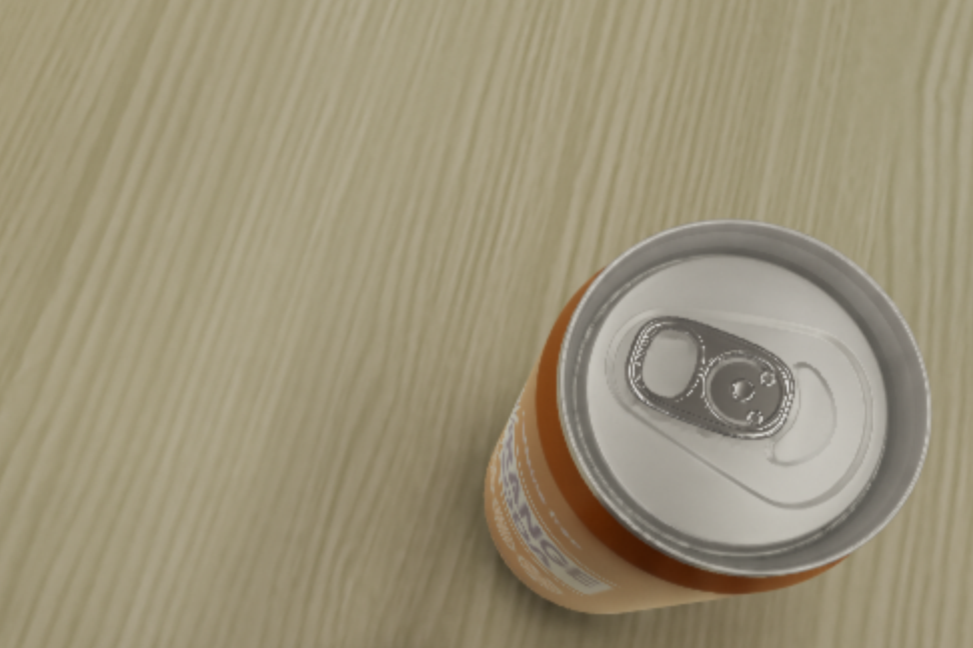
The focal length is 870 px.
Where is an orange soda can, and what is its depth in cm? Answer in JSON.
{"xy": [681, 489], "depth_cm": 12.4}
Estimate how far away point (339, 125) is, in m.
0.252
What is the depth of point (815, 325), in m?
0.130
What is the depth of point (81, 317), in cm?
23.8
